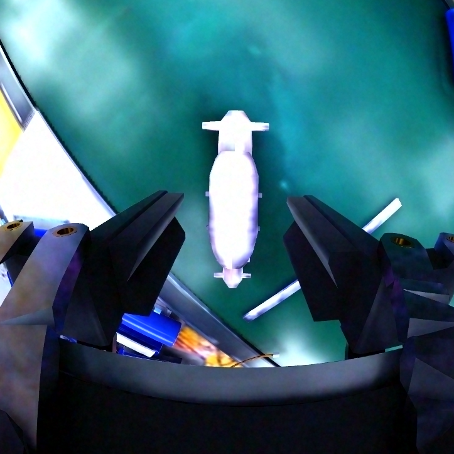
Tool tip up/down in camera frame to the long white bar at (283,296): Down
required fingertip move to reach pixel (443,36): Right 0.158 meters, up 0.132 meters and forward 0.036 meters
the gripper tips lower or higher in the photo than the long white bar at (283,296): Higher
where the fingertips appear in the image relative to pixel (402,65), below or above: Below
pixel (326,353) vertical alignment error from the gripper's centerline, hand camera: Down 0.146 meters
